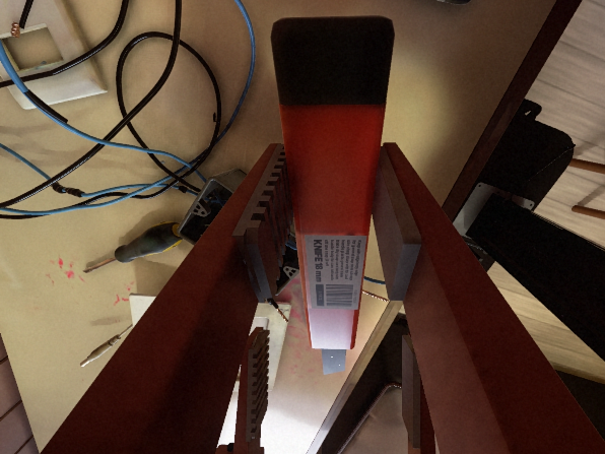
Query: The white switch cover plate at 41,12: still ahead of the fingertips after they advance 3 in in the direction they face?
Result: Yes
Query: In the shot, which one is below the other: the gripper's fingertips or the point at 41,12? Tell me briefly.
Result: In the shot, the gripper's fingertips are below the point at 41,12.
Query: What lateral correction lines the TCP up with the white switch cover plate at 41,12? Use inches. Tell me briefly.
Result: Maybe 8.7 in to the left.
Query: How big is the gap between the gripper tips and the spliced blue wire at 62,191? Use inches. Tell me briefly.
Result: Around 10.1 in to the spliced blue wire at 62,191.
